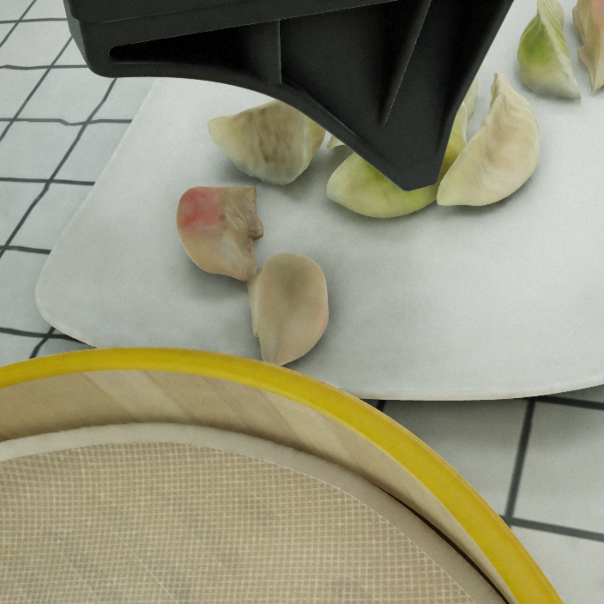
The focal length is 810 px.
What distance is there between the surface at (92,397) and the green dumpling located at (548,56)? 19.9 cm
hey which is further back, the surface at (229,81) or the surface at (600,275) the surface at (600,275)
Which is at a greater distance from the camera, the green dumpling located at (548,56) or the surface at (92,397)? the green dumpling located at (548,56)
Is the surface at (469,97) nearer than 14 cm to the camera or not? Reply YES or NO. NO
